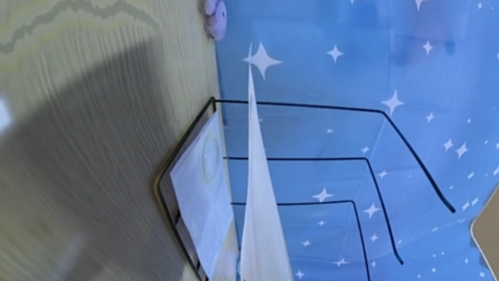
In the robot's wrist image, does the tool tip move up or down to aim at the small purple plush toy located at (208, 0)? Tell me briefly. Answer: Up from the camera's view.
The gripper tips — how far from the black wire storage rack located at (178, 145)? Tell me briefly. Answer: 0.148 m.
Along the direction of approach, how far does the small purple plush toy lie ahead of the tips? Tell me briefly. Answer: 0.193 m in the pointing direction.
Is the small purple plush toy positioned to the left or right of the gripper in this frame? Tell me briefly. Answer: Should be left.
